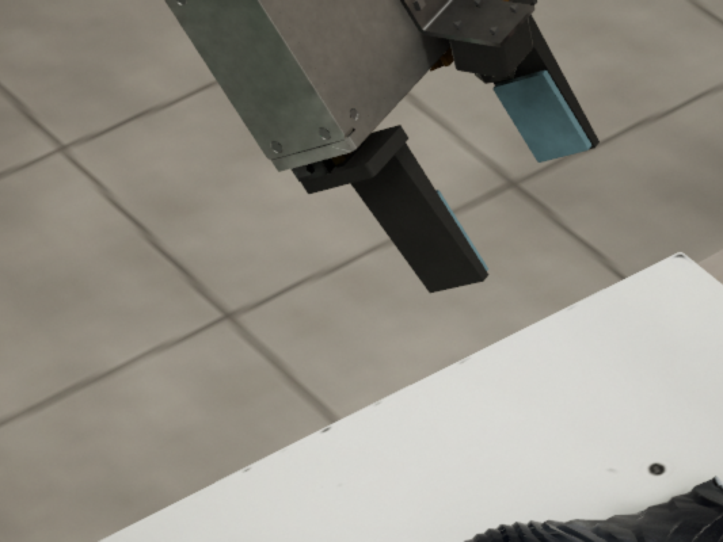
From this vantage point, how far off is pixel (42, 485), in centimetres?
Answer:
302 centimetres.
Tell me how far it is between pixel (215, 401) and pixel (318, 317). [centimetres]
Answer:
16 centimetres.
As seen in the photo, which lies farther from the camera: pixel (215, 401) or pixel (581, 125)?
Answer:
Pixel (215, 401).
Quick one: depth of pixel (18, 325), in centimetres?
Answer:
321 centimetres.
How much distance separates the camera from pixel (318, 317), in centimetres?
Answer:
318 centimetres.
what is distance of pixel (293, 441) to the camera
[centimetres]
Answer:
305 centimetres.
